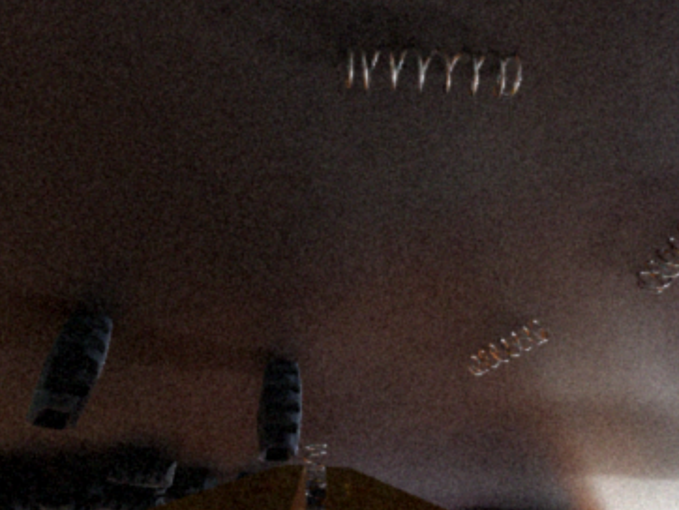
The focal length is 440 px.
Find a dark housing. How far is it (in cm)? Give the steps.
Position in the image: (60, 372)
Edges: (49, 427), (94, 313)
Size in the image = sqrt((94 - 49)^2 + (427 - 313)^2) = 123 px
Real size: about 2.1 cm
Depth = focal length * real size / size in the image = 440 * 2.1 / 123 = 7.5 cm
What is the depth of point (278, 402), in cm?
9.4
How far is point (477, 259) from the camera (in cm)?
7.8
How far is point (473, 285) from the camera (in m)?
0.084
